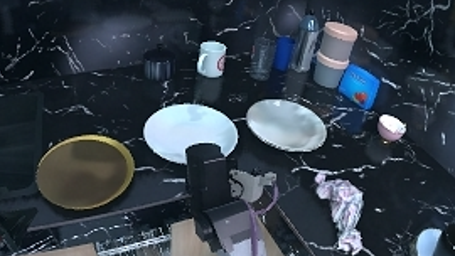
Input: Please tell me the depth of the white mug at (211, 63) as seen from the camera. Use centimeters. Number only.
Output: 100.8
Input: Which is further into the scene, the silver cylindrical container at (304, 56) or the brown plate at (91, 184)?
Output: silver cylindrical container
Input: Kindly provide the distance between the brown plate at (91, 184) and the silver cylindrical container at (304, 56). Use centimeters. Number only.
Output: 90.2
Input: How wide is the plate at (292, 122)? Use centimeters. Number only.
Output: 23.1
